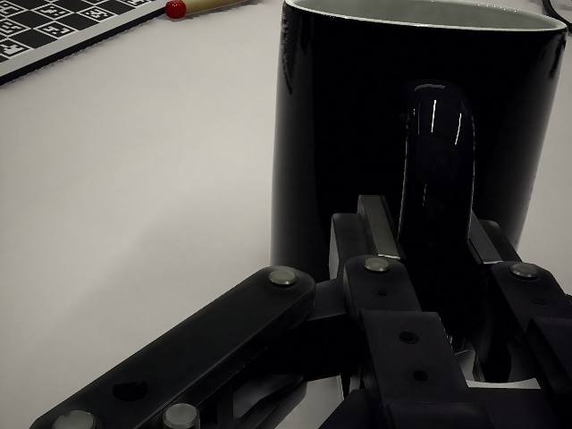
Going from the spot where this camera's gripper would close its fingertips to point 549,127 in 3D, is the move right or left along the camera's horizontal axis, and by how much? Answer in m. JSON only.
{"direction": "right", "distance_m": 0.122}

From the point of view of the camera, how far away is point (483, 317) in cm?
13.2

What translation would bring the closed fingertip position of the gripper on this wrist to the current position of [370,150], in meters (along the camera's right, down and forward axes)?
(-0.009, -0.021, 0.002)

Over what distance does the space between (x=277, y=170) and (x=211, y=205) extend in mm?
84

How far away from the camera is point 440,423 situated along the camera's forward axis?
77mm

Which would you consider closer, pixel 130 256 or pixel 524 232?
pixel 130 256

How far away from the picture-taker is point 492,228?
0.157 meters

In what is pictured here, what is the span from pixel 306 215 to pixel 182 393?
10.6 centimetres

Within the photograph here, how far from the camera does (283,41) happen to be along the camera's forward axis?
189 millimetres

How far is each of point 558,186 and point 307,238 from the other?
18.5cm

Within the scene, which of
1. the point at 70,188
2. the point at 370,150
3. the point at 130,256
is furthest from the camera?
the point at 70,188

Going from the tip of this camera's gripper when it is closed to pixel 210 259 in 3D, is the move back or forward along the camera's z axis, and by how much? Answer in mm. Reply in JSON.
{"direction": "forward", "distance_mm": 80}

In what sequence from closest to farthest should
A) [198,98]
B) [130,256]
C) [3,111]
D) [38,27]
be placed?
[130,256]
[3,111]
[198,98]
[38,27]

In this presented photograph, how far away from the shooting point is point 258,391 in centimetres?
11.8

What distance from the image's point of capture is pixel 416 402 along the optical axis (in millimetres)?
81

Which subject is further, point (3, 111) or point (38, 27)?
point (38, 27)

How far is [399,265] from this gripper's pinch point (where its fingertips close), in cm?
4.5

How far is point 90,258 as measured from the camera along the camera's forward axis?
0.244 metres

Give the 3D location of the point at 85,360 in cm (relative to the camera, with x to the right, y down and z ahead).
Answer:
(-6.2, 4.5, 20.4)

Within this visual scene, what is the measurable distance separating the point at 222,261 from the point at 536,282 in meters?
0.146

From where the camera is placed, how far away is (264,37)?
45.8 cm

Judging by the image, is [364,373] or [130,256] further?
[130,256]

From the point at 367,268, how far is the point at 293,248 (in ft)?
0.254

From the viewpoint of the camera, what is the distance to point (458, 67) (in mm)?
161

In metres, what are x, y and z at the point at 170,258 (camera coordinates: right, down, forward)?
(-0.044, 0.017, 0.249)

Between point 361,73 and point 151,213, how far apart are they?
0.134m

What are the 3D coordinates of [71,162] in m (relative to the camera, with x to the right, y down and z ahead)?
(-0.097, -0.024, 0.298)
